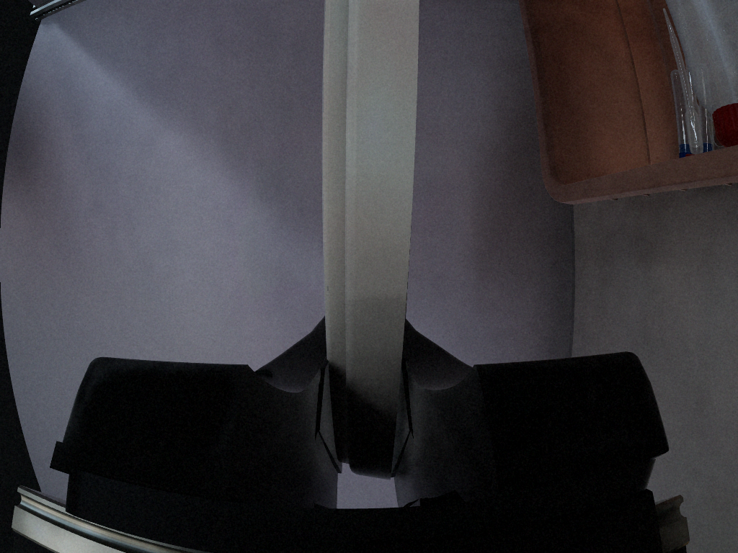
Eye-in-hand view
In camera coordinates, the clear pipette near (x=690, y=114) has a depth of 19.6 cm.
Along the camera's viewing axis, pixel (x=605, y=158) is 24.0 cm out.
From the viewpoint of this photo, pixel (x=610, y=308) is 36.2 cm away.
The camera's distance to pixel (x=293, y=411) comes out to 5.3 cm.
From the lens, pixel (x=731, y=250) is about 19.2 cm away.
Comparing pixel (x=221, y=513) and pixel (x=727, y=477), the more distant object is pixel (x=727, y=477).
The estimated depth of pixel (x=329, y=107) from the camera is 6.4 cm.
